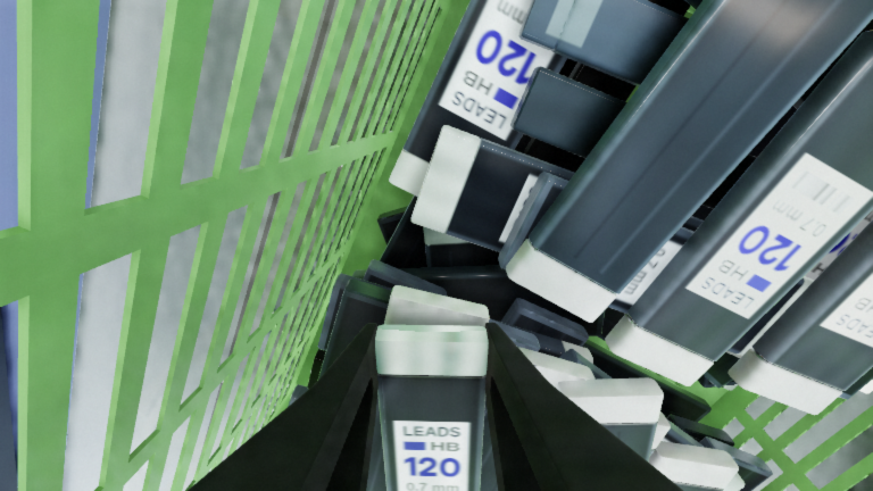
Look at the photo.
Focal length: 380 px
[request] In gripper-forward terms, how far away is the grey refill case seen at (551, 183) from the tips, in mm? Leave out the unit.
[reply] 19
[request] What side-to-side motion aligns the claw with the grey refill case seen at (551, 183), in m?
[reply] 0.034 right
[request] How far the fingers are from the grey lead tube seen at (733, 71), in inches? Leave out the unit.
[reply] 4.0
